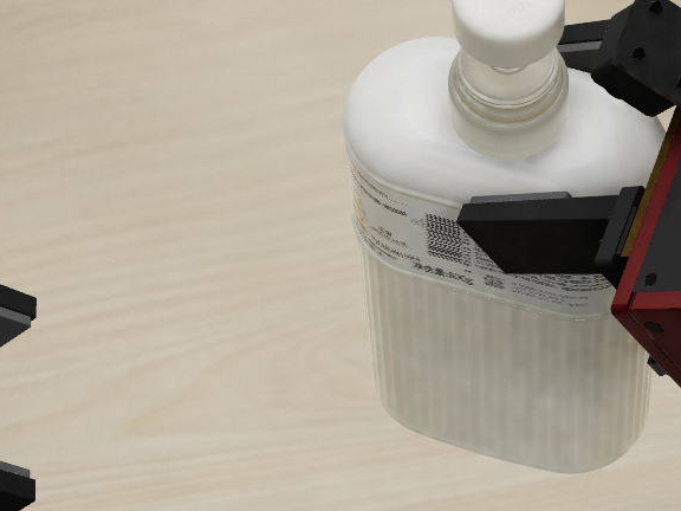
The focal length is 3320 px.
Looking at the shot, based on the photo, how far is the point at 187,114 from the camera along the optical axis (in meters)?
1.351

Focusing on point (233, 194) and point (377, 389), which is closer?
point (377, 389)

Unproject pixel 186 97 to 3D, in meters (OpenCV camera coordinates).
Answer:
(-0.063, -0.064, 1.355)

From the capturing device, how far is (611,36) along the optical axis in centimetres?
93.7

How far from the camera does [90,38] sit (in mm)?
1370

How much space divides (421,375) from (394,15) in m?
0.304

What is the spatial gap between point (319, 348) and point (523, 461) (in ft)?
0.615

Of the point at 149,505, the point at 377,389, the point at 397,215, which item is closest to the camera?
the point at 397,215

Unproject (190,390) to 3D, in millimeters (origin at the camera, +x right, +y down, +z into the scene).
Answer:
(-58, 53, 1290)

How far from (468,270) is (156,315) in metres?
0.302

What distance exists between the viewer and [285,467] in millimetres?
1272

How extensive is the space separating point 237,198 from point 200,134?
3.4cm

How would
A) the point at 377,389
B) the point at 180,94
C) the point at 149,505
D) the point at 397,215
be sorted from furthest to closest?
the point at 180,94 → the point at 149,505 → the point at 377,389 → the point at 397,215

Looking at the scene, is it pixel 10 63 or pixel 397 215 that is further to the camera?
pixel 10 63

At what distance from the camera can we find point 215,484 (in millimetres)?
1270

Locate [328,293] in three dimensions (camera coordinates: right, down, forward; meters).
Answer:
(-0.005, 0.015, 1.308)

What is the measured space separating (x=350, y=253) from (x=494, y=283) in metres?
0.292

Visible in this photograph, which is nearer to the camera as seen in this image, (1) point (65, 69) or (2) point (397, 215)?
(2) point (397, 215)

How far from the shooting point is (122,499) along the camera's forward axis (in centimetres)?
126.8

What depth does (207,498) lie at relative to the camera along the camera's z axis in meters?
1.267

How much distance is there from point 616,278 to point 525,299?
0.323ft

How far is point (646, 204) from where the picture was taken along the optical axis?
936 millimetres

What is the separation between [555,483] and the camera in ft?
4.149
